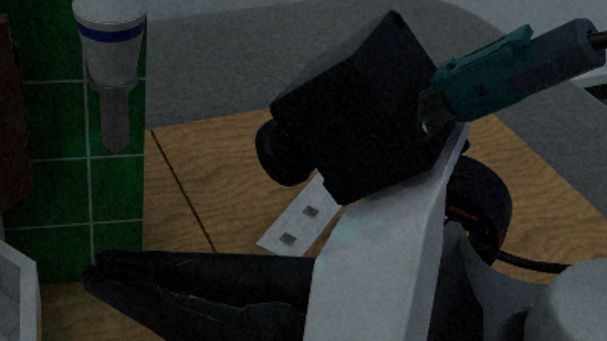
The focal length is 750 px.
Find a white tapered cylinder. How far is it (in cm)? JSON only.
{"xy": [115, 51], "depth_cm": 21.9}
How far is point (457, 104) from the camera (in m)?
0.16
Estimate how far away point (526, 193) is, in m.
0.45
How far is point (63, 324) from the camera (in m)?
0.35
